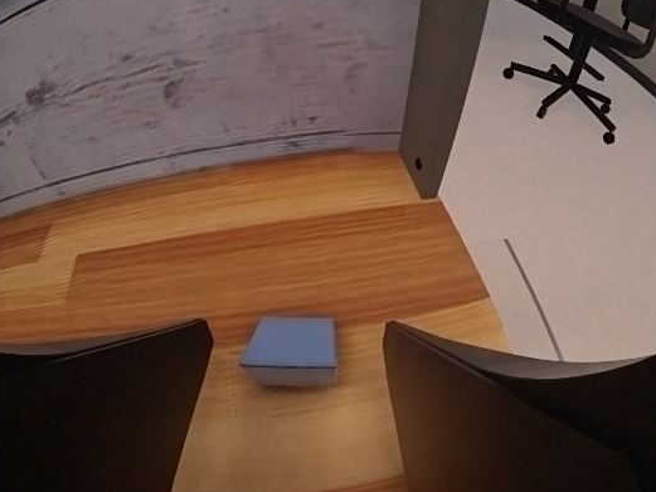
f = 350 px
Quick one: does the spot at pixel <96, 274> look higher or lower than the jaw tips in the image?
Higher.

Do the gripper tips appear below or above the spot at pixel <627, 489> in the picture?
Above.

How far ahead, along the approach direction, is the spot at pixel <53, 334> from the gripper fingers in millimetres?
8 millimetres.

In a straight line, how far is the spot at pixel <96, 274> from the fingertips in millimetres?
116 millimetres.

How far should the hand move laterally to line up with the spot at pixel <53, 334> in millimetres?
Left by 123 millimetres.

